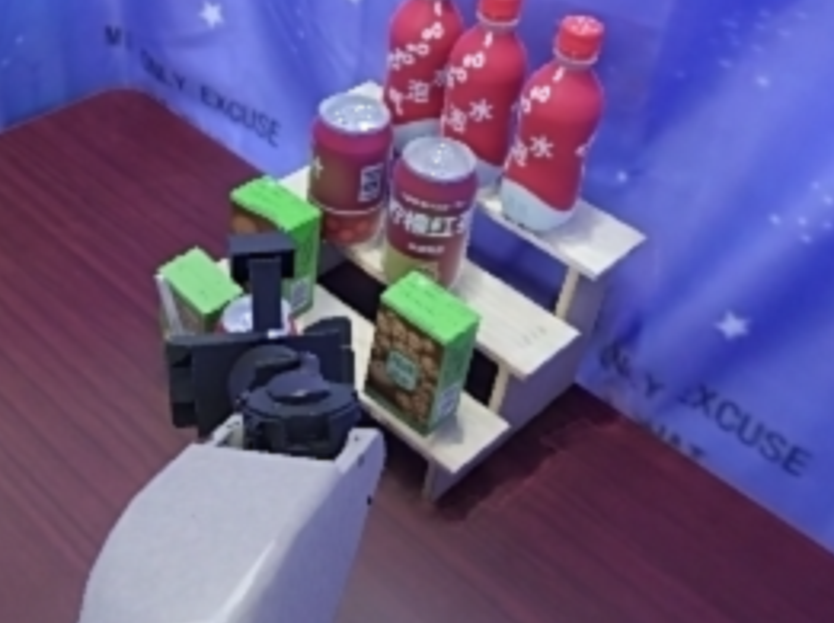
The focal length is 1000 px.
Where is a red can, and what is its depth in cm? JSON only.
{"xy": [426, 196], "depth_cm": 72.5}
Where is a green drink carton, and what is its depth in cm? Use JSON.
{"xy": [413, 337], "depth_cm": 71.4}
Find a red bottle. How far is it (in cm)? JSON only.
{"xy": [573, 113], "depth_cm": 68.8}
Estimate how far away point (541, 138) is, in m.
0.71
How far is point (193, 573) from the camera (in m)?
0.44
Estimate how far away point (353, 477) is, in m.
0.52
